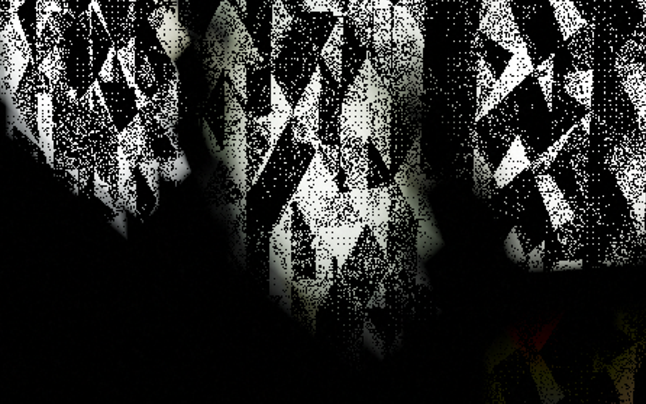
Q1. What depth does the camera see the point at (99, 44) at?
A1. 1.30 m

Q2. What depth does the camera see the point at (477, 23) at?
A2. 1.13 m

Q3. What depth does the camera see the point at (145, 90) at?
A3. 1.28 m

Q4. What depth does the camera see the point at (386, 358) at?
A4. 1.21 m

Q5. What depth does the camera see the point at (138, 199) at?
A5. 1.31 m

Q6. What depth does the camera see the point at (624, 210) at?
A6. 1.10 m

